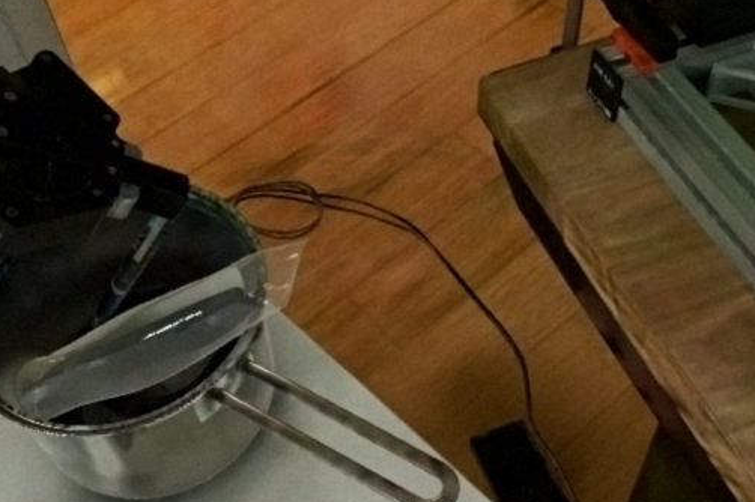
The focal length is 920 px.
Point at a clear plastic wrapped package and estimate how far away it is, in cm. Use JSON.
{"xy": [119, 361], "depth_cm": 49.8}
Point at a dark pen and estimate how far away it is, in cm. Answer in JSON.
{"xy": [151, 241], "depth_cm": 51.1}
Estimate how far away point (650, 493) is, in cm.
66.3
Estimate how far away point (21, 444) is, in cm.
56.8
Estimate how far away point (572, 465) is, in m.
1.251
